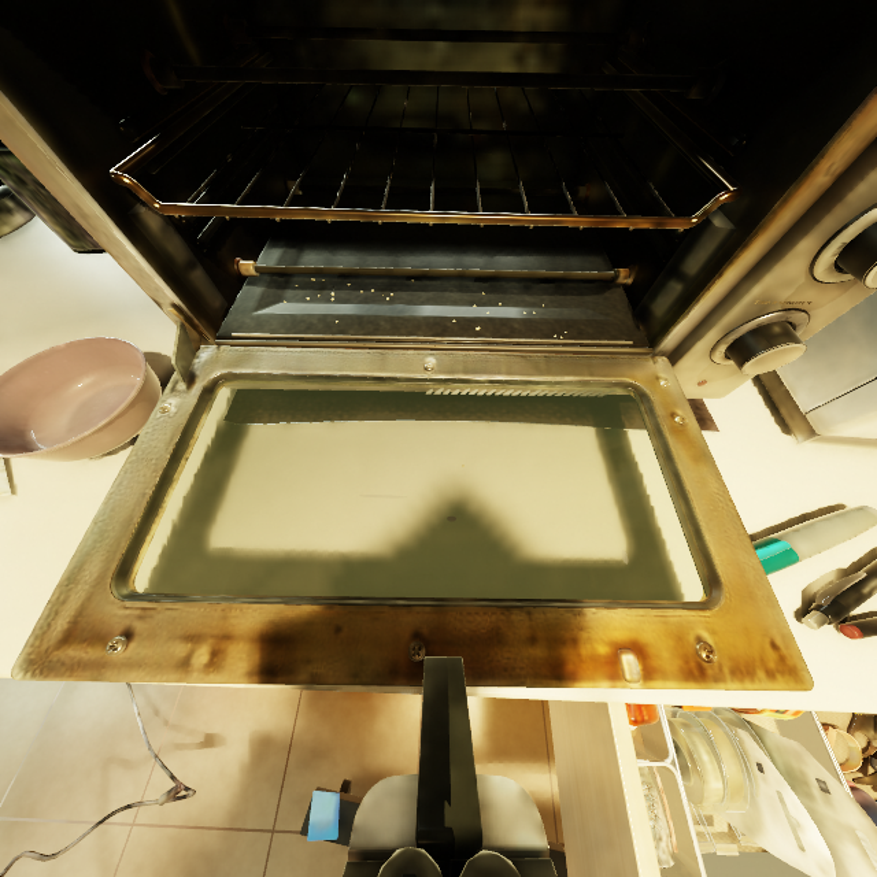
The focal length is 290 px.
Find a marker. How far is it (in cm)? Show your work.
Position in the image: (825, 526)
Edges: (811, 519), (824, 552)
Apparent span = √((824 − 811)² + (552 − 519)²) = 35 px
Physical span ≈ 2.4 cm
Distance = focal length × physical span ÷ apparent span = 290 × 2.4 ÷ 35 = 19.9 cm
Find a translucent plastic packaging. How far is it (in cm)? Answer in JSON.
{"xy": [795, 828], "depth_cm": 22.8}
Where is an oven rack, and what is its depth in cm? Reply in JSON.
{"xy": [725, 182], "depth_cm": 14.9}
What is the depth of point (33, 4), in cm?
11.6
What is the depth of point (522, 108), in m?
0.30
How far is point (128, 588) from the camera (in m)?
0.14
